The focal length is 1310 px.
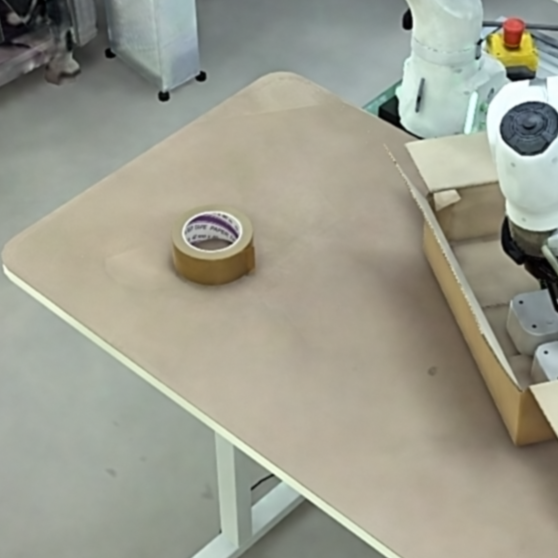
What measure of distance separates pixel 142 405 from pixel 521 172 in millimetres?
1506

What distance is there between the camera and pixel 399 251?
1.81 meters

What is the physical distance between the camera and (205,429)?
8.948 ft

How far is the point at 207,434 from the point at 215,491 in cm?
14.6

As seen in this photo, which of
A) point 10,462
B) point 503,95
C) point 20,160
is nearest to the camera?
point 503,95

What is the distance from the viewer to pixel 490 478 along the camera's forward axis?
1530 millimetres

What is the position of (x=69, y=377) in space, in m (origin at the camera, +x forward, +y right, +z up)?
(2.833, -0.445, -0.210)

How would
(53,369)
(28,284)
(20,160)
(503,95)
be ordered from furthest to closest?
(20,160) → (53,369) → (28,284) → (503,95)

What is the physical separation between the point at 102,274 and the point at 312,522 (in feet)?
3.16

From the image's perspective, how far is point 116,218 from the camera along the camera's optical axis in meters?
1.86

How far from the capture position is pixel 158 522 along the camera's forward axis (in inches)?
100.97

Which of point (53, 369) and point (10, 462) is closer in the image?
point (10, 462)

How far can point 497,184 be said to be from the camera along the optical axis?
175.2 cm

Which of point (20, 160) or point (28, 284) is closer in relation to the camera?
point (28, 284)

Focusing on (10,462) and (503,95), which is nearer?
(503,95)

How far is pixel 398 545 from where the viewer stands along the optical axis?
4.811 feet

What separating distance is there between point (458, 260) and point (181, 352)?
0.40m

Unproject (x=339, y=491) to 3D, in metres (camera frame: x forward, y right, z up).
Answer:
(1.520, 0.070, -0.246)

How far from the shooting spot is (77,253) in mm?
1810

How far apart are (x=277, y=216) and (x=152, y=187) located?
0.624 feet

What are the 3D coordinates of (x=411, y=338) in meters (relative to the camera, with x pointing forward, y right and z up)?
(1.691, 0.171, -0.077)

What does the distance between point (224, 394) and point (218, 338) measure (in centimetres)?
9.5

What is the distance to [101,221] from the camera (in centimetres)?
185.6
